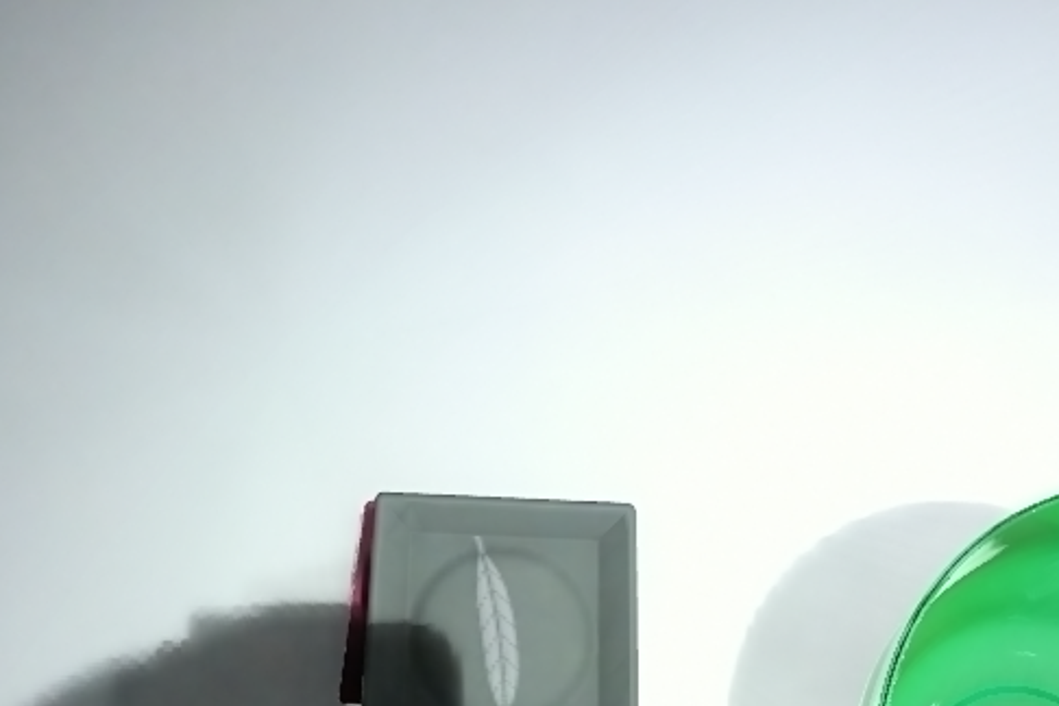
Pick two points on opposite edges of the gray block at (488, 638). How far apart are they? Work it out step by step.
Physical size ≈ 5.4 cm
Edges: (366, 633), (638, 645)
Apparent size = √((638 - 366)² + (645 - 633)²) = 272 px
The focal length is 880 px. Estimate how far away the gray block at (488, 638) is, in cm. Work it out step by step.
Distance from the camera = focal length · physical size / apparent size = 880 · 5.4 / 272 = 17.5 cm
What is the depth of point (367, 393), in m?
0.305
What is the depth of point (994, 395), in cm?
30.6
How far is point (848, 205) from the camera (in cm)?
32.8
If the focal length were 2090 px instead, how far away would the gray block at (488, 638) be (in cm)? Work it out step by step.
Distance from the camera = focal length · physical size / apparent size = 2090 · 5.4 / 272 = 41.5 cm
